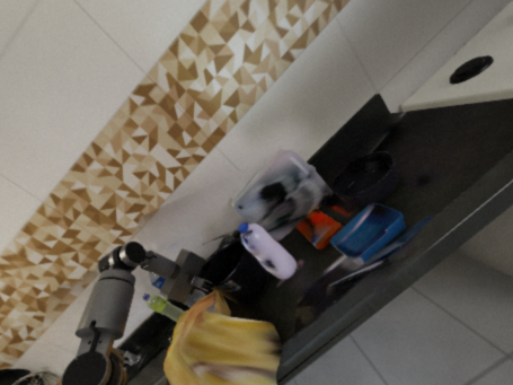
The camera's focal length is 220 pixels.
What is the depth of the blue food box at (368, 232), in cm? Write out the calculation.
True size: about 16.4 cm
Edges: (344, 254), (394, 210)
Apparent size = sqrt((394 - 344)^2 + (254 - 210)^2) = 67 px
Depth = focal length * true size / apparent size = 220 * 16.4 / 67 = 53.9 cm
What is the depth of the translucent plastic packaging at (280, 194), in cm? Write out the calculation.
True size: about 26.6 cm
Edges: (257, 171), (304, 218)
Apparent size = sqrt((304 - 257)^2 + (218 - 171)^2) = 66 px
Depth = focal length * true size / apparent size = 220 * 26.6 / 66 = 88.7 cm
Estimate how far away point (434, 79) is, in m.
0.892
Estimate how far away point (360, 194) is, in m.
0.659
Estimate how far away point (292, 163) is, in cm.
80.4
